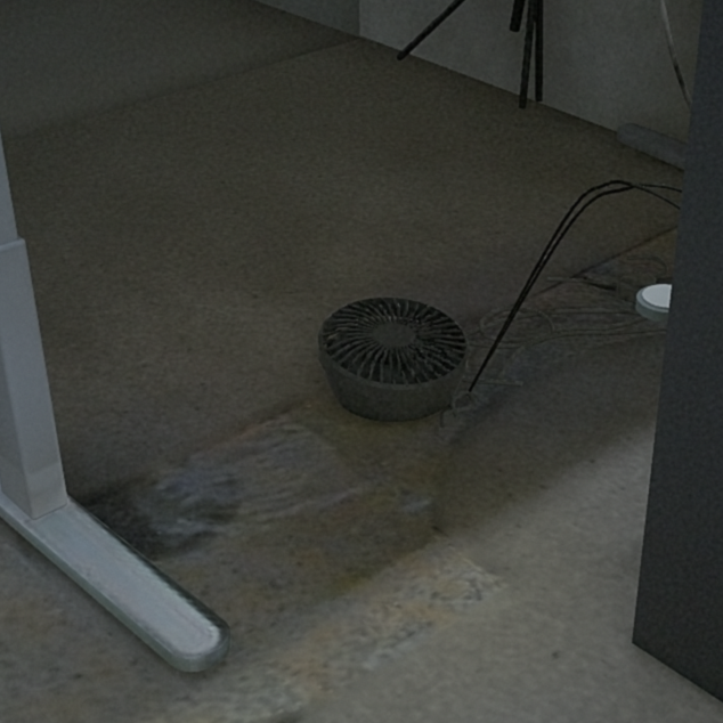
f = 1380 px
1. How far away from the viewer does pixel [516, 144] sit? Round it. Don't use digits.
two hundred sixty-six centimetres
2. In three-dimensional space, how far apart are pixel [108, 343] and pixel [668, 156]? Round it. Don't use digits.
one hundred eleven centimetres
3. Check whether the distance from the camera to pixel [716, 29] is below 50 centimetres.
no
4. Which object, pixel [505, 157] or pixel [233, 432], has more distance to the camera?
pixel [505, 157]
